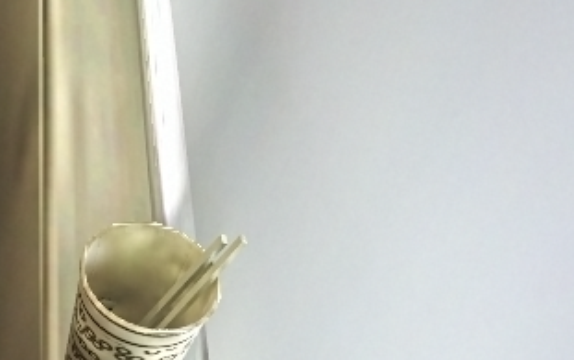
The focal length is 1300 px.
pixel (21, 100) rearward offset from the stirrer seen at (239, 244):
395 mm
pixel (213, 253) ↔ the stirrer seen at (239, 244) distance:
25 mm
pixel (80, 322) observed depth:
788 mm
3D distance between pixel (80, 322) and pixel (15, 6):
611 mm
